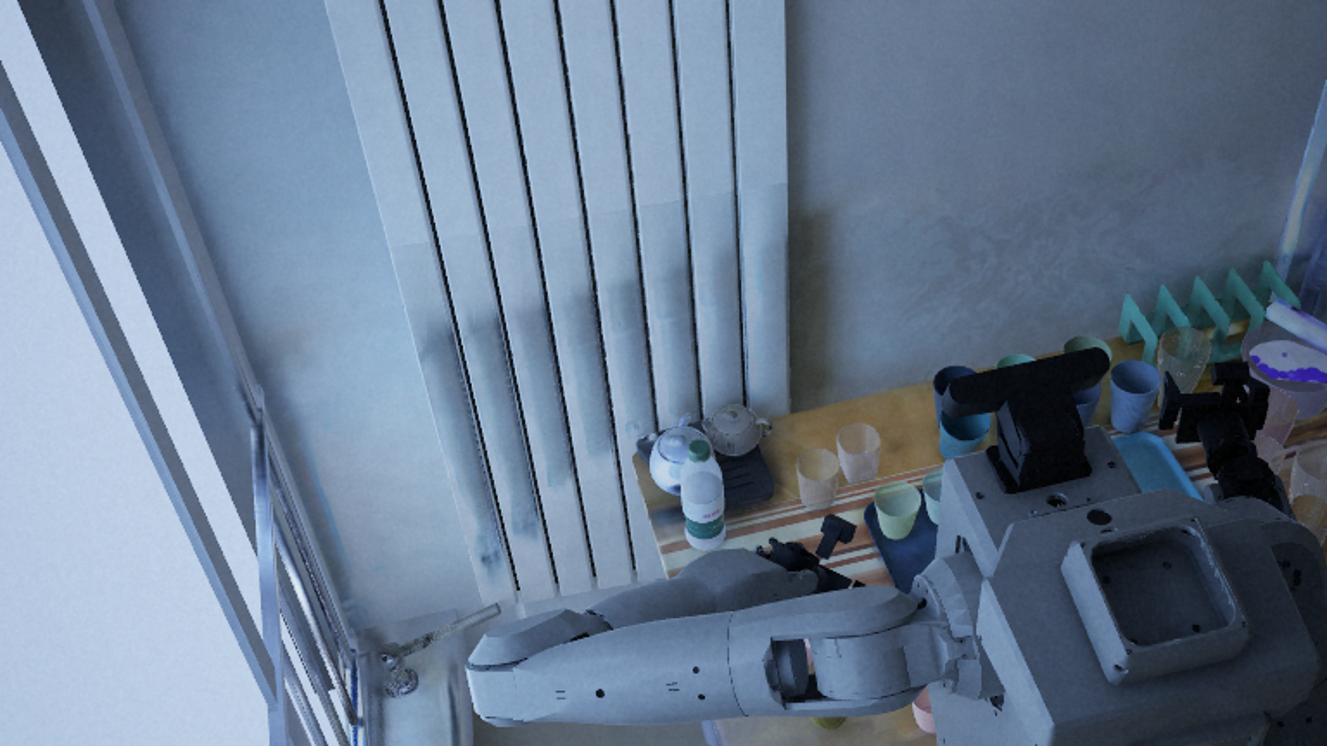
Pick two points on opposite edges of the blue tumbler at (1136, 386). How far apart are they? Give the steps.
Physical size ≈ 11.6 cm
Opposite edges: (1136, 361), (1136, 431)
Size in the image = 431 - 361 = 70 px
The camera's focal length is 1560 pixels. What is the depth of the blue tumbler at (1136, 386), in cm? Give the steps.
Depth = focal length * physical size / size in the image = 1560 * 11.6 / 70 = 258.5 cm
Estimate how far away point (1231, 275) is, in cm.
270.2
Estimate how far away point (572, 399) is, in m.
2.575
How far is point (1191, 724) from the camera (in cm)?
142.0
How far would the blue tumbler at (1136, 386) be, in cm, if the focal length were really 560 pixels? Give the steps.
Depth = focal length * physical size / size in the image = 560 * 11.6 / 70 = 92.8 cm
